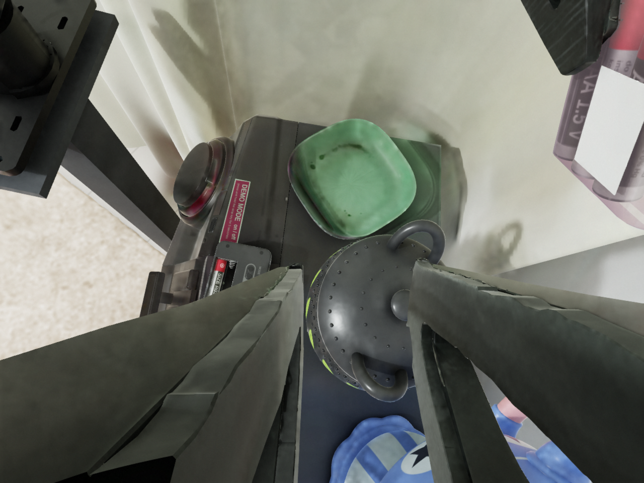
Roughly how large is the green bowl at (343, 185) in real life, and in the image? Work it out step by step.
Actual span ≈ 13.4 cm
Edges: (320, 130), (383, 226)
Span in pixels = √((383 - 320)² + (226 - 130)²) = 115 px
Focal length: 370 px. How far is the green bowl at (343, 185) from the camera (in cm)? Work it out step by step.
Distance = focal length × actual span / span in pixels = 370 × 13.4 / 115 = 43.1 cm
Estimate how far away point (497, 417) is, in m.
0.257
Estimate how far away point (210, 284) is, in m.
0.386
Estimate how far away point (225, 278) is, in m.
0.397
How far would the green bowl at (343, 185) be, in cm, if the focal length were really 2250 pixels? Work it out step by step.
Distance = focal length × actual span / span in pixels = 2250 × 13.4 / 115 = 262.2 cm
